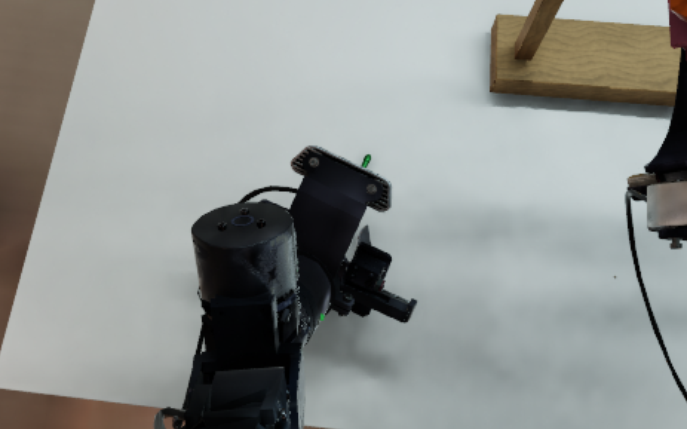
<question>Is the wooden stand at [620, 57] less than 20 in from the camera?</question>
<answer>No</answer>
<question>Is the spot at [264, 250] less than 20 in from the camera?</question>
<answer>Yes</answer>
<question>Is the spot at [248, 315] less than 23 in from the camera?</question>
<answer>Yes</answer>
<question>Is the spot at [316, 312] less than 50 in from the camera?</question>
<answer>Yes</answer>
